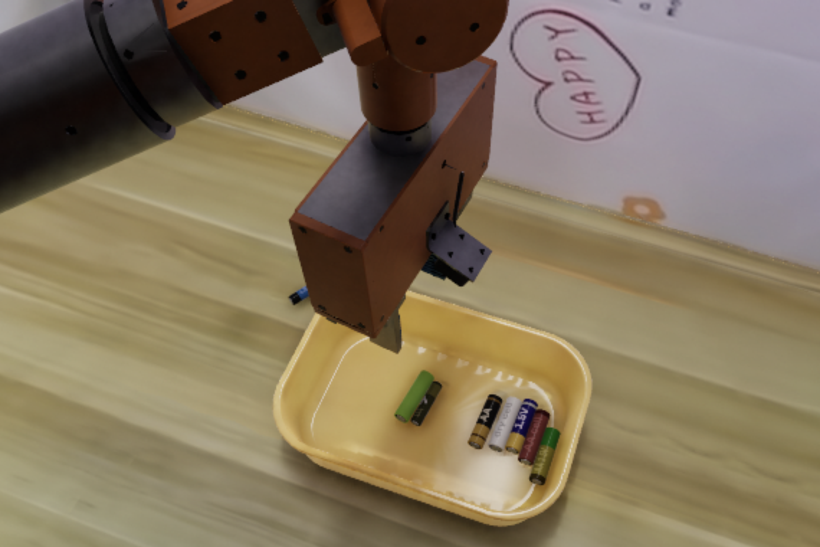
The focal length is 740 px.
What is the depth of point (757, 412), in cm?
66.9
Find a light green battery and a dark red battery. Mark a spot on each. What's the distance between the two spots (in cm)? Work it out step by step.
Light green battery: pixel (410, 408), depth ≈ 65.1 cm
Dark red battery: pixel (524, 457), depth ≈ 62.8 cm
Offset in the image plane ≈ 10.5 cm
Depth offset = 65.1 − 62.8 = 2.3 cm
Distance = √(offset in the image plane² + depth offset²) = √(10.5² + 2.3²) = 10.7 cm
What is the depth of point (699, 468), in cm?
64.1
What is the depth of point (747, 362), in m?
0.695
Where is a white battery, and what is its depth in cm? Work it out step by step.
Location: (508, 410)
Edges: (494, 450), (515, 397)
Size in pixels = √((515 − 494)² + (450 − 397)²) = 57 px
Physical size ≈ 5.2 cm
Distance from the camera = focal length × physical size / size in pixels = 740 × 5.2 / 57 = 67.5 cm
